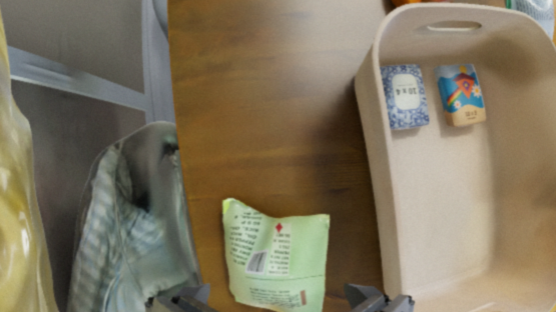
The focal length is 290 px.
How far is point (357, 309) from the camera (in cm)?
12.1
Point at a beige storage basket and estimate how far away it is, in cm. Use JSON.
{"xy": [486, 211], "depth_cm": 29.3}
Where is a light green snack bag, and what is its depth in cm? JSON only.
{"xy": [287, 272], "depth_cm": 23.9}
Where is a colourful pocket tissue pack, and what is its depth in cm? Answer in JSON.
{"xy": [453, 80], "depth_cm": 25.1}
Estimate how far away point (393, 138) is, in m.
0.29
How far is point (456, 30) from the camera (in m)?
0.20
